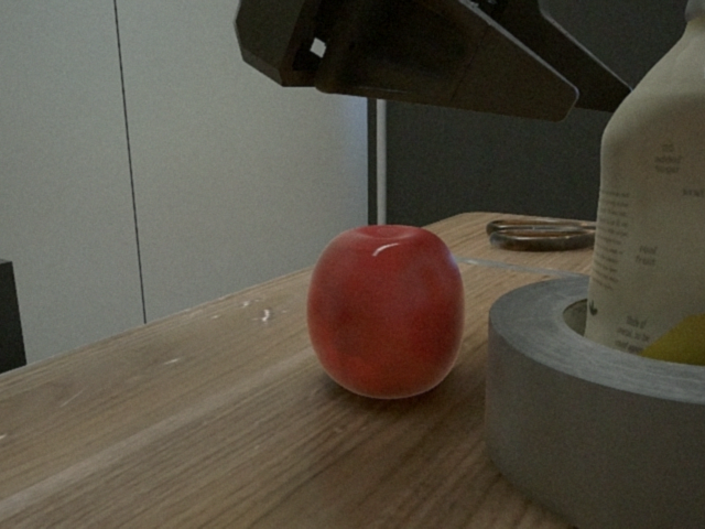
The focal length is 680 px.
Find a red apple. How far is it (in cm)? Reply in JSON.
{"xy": [378, 305], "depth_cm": 27.2}
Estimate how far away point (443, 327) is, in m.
0.280
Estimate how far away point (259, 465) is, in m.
0.248
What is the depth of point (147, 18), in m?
1.417
